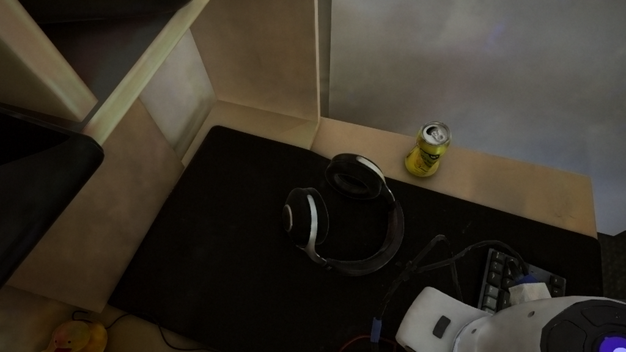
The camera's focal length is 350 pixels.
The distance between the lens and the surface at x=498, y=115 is 1.083 metres.
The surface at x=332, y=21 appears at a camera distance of 0.980 metres.
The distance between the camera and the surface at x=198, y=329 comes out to 0.564 metres.
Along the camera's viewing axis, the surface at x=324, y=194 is 0.709 metres out.
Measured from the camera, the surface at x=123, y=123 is 0.535 metres away.
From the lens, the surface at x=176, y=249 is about 0.644 metres away.
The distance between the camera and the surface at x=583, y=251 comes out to 0.641 metres.
